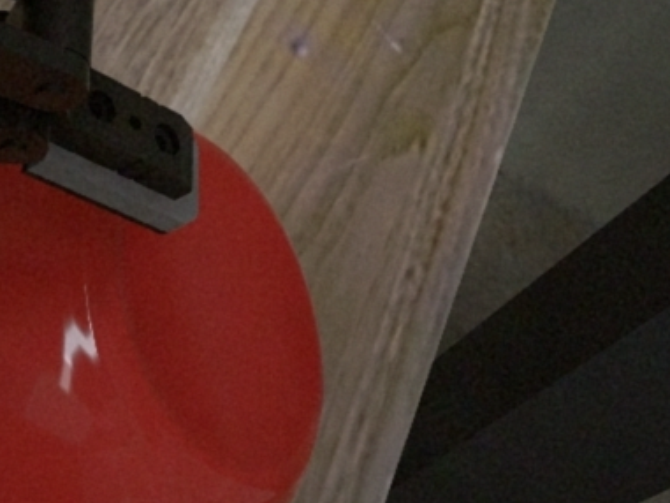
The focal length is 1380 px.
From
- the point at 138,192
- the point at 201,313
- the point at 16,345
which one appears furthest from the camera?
the point at 201,313

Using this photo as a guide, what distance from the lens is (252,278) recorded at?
0.352m

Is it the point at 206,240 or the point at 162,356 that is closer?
the point at 162,356

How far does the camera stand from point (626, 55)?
58.98 inches

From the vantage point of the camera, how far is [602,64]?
59.81 inches

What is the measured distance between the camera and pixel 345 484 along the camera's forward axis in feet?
1.422

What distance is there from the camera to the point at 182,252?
32.8 cm

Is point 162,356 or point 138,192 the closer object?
point 138,192

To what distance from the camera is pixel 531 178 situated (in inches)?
67.01

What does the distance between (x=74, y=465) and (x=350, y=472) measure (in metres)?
0.156

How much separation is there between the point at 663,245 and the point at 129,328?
701 mm

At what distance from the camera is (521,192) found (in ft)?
5.551

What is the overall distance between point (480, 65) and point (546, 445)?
0.600 meters

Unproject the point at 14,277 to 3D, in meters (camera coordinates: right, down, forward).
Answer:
(-0.068, 0.005, 0.294)

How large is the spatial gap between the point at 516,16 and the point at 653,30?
95.2 centimetres

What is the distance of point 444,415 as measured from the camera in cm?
119.6

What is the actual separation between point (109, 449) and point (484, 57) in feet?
0.950

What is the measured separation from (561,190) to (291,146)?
1.256 metres

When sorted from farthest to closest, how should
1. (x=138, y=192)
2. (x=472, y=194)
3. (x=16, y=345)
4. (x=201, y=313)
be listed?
1. (x=472, y=194)
2. (x=201, y=313)
3. (x=16, y=345)
4. (x=138, y=192)

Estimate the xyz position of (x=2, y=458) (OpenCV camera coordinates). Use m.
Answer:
(-0.070, 0.044, 0.292)

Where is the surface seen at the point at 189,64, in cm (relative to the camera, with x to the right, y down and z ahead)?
(-5.1, -6.5, 47.9)

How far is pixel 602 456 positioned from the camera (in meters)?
1.068

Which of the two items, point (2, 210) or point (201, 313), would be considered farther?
point (201, 313)
